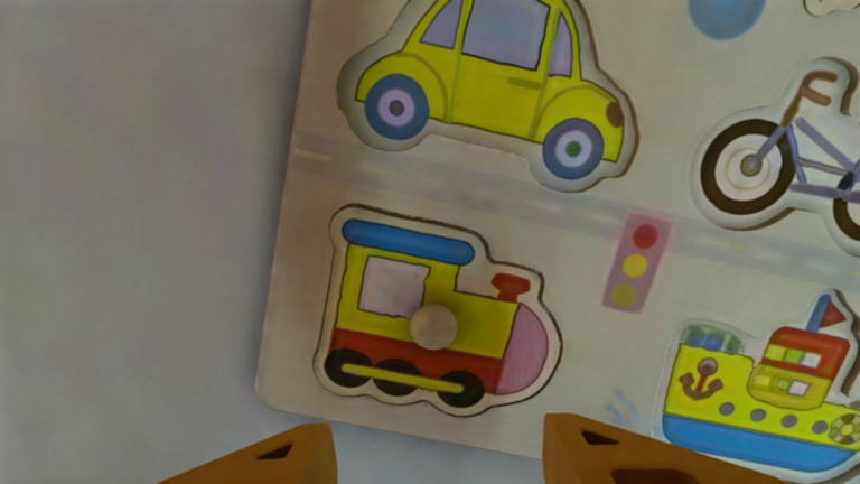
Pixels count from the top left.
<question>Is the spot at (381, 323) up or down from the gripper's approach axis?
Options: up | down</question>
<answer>down</answer>
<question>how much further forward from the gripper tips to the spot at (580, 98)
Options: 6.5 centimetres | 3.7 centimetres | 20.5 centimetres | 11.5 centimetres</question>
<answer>6.5 centimetres</answer>
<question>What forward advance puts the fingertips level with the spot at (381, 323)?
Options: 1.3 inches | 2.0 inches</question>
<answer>2.0 inches</answer>
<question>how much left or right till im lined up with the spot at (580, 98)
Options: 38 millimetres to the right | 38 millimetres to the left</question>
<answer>38 millimetres to the right</answer>
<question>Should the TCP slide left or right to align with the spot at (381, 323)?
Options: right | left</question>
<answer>left</answer>
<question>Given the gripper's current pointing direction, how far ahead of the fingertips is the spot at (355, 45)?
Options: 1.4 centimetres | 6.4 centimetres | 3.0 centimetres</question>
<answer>6.4 centimetres</answer>
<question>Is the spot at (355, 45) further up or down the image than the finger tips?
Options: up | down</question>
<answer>up</answer>
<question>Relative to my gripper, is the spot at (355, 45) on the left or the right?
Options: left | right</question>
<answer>left</answer>
